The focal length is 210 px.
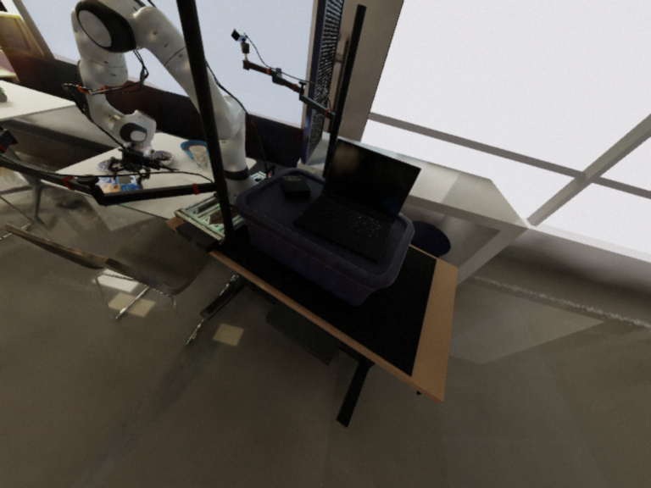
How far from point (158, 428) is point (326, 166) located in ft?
5.085

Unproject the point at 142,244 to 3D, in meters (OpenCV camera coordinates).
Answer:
(-1.086, 0.003, 1.222)

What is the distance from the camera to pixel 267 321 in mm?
1377

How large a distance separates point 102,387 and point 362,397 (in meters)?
1.443

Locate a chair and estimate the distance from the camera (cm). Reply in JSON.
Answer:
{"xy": [154, 250], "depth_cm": 121.4}

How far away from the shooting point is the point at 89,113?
807mm

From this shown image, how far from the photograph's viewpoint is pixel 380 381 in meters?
1.364

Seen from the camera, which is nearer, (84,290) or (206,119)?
(206,119)

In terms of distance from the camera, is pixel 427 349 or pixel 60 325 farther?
pixel 60 325

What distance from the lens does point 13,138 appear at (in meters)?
0.558

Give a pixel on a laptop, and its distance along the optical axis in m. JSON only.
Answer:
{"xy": [353, 211], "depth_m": 0.780}

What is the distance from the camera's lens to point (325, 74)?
51.76 inches

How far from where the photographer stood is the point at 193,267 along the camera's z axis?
1.188m

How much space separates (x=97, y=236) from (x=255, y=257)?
70.83 inches

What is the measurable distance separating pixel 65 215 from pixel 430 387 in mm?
2855

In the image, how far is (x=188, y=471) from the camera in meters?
0.960

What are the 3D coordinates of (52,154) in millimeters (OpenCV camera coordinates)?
(-2597, -850, 1954)

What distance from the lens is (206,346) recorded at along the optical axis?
1.310 meters

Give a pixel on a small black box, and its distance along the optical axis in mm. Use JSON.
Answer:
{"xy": [293, 190], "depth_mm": 768}

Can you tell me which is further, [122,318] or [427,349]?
[122,318]

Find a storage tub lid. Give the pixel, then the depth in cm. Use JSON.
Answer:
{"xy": [263, 209], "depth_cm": 72.2}
